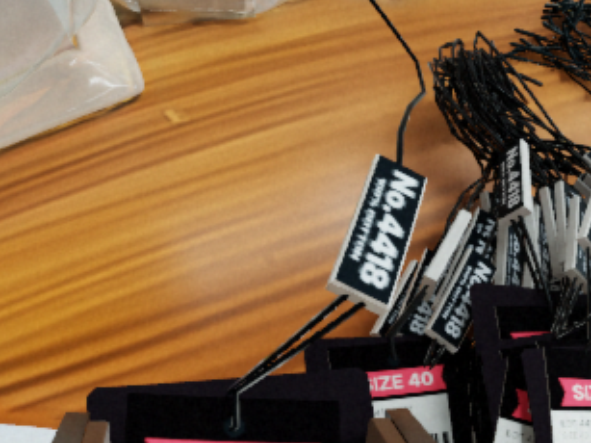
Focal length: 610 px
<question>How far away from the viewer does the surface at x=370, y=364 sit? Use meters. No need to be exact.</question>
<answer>Close to 0.16 m.</answer>
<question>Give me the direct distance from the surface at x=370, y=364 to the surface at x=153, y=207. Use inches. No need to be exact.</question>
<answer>Estimated: 4 in.</answer>
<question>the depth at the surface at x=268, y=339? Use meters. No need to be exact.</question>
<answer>Estimated at 0.19 m.</answer>
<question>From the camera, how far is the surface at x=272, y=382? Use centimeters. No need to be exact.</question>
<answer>I'd say 10 cm.</answer>
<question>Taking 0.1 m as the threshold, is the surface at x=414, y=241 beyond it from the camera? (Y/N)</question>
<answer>Y.</answer>
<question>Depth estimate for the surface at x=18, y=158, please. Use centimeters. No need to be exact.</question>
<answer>It's roughly 24 cm from the lens.</answer>
